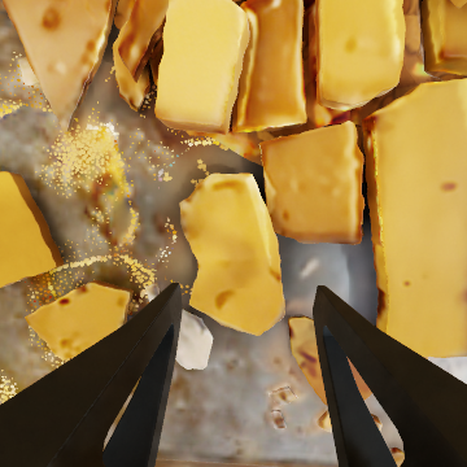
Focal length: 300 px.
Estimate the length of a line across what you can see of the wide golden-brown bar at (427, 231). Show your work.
Actual size ≈ 12.9 cm
Edge pixels: (422, 83), (433, 358)
Apparent size = sqrt((433 - 422)^2 + (358 - 83)^2) = 275 px
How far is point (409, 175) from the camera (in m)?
0.13
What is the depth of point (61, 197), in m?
0.15
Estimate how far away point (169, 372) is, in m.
0.10
